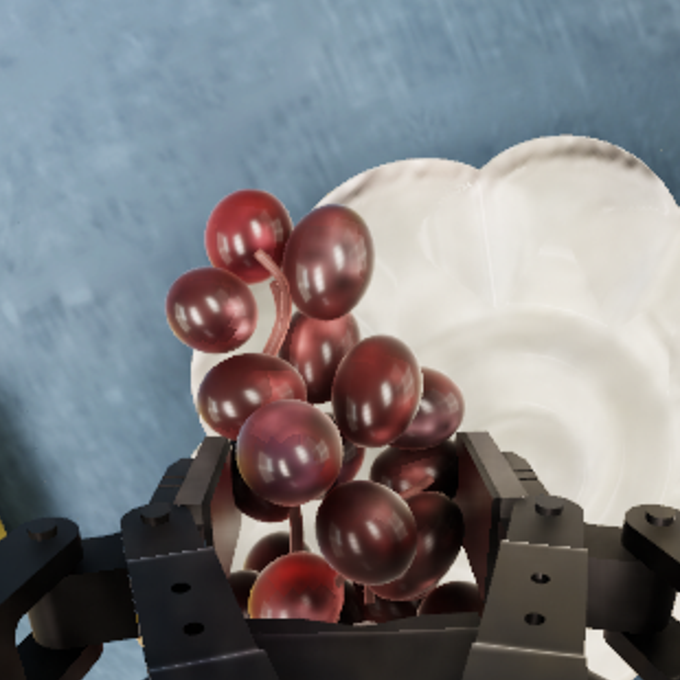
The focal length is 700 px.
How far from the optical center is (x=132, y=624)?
4.15 inches

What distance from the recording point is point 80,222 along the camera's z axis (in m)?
0.191

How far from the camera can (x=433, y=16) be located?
0.178 meters

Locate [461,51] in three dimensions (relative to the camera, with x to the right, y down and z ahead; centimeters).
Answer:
(3.3, -8.0, 18.1)

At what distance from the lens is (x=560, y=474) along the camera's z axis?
17.3 cm

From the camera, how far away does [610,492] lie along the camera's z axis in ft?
0.587

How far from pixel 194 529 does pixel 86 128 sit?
0.129 metres

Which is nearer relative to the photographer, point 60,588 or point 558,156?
point 60,588

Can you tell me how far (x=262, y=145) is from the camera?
18.7cm

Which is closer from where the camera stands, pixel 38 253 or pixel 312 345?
pixel 312 345

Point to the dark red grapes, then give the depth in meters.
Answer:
(275,393), 0.131 meters

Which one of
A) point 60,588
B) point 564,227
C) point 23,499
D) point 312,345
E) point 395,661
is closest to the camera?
point 395,661

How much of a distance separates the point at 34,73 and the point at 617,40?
0.166 meters

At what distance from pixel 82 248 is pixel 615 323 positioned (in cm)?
14.5

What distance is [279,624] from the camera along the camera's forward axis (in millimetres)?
85

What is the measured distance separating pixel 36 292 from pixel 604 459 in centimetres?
16.7

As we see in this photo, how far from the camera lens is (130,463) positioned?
209 millimetres

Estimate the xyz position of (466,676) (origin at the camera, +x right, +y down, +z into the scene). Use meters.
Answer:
(0.012, 0.032, 0.061)
